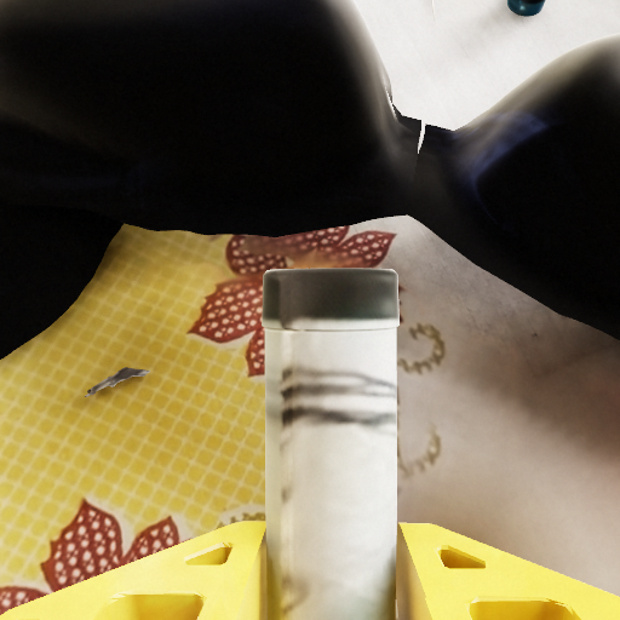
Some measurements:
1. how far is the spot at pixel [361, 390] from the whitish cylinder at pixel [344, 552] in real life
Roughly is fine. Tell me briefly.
Straight line: 2 cm.
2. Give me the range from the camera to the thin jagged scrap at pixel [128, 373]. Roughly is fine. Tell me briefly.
About 19 cm from the camera.
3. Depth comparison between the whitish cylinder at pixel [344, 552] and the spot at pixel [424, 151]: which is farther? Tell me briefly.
My answer is the spot at pixel [424, 151].
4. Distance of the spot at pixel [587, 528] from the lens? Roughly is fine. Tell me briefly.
Looks like 18 cm.
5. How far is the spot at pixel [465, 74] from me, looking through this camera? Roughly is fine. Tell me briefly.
It's about 24 cm away.
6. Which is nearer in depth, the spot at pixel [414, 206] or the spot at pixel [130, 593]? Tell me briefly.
It's the spot at pixel [130, 593].
